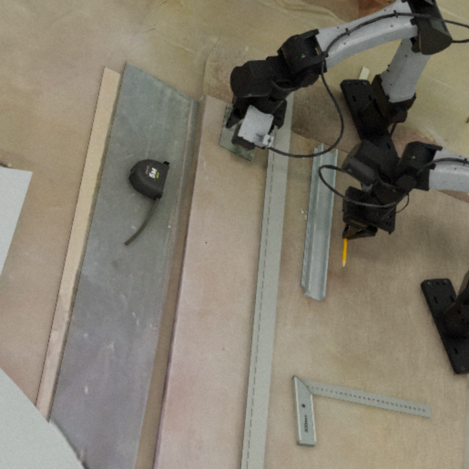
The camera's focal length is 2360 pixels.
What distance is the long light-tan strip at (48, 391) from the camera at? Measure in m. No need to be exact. roughly 4.0 metres
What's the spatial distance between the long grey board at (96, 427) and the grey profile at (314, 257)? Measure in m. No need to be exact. roughly 0.6 metres
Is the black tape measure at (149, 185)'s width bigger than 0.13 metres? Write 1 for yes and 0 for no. 0
